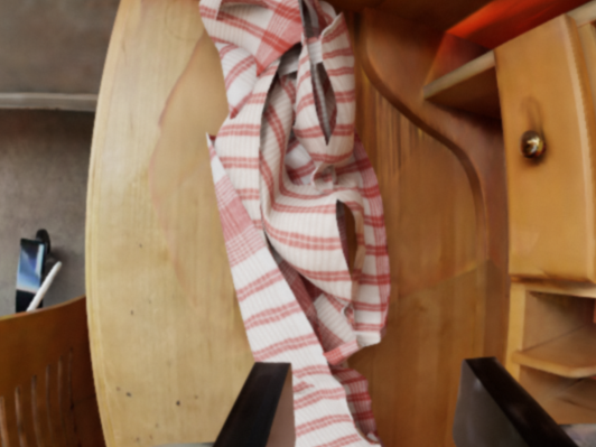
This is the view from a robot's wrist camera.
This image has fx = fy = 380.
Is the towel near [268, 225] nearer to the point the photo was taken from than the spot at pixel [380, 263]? Yes
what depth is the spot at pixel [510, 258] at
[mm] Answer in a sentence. The range from the camera to the spot at pixel [510, 258] is 273 mm.
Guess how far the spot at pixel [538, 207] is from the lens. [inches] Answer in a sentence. Seen from the camera, the spot at pixel [538, 207] lies at a depth of 9.6 in.
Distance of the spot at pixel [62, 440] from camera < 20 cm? No
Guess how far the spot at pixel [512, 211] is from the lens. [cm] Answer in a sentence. The spot at pixel [512, 211] lies at roughly 27.1 cm from the camera.
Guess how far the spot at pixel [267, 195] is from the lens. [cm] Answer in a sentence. The spot at pixel [267, 195] lies at roughly 29.2 cm from the camera.
